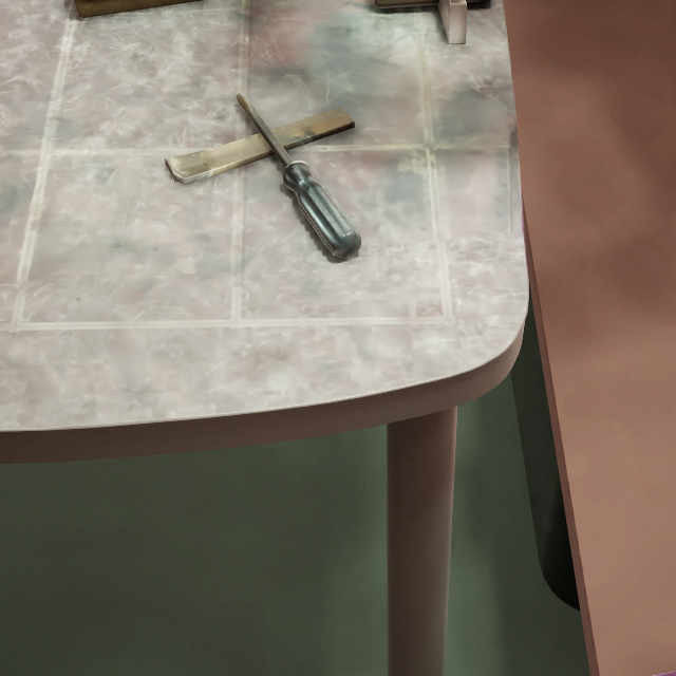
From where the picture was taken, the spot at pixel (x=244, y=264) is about 104.8 centimetres away.
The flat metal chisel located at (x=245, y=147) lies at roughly 112.5 centimetres from the camera.
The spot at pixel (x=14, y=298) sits 102.5 centimetres from the camera.
